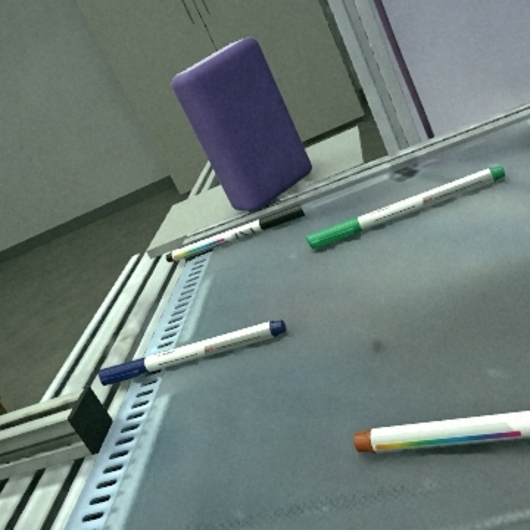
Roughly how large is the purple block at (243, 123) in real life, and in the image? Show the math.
Actual span ≈ 14.0 cm
Edges: (210, 56), (279, 194)
Span in pixels = √((279 − 210)² + (194 − 56)²) = 154 px
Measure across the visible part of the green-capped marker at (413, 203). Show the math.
Actual span ≈ 14.0 cm
Edges: (307, 243), (503, 170)
Span in pixels = √((503 − 307)² + (243 − 170)²) = 209 px
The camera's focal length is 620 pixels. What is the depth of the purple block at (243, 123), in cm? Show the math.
Depth = focal length × actual span ÷ span in pixels = 620 × 14.0 ÷ 154 = 56.4 cm
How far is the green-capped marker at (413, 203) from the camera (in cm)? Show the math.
Depth = focal length × actual span ÷ span in pixels = 620 × 14.0 ÷ 209 = 41.5 cm
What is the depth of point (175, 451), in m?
0.33
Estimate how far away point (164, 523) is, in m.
0.29
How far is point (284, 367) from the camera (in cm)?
35.4
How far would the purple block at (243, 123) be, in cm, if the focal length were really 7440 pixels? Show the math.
Depth = focal length × actual span ÷ span in pixels = 7440 × 14.0 ÷ 154 = 676.4 cm
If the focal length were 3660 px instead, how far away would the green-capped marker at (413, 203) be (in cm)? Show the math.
Depth = focal length × actual span ÷ span in pixels = 3660 × 14.0 ÷ 209 = 245.2 cm
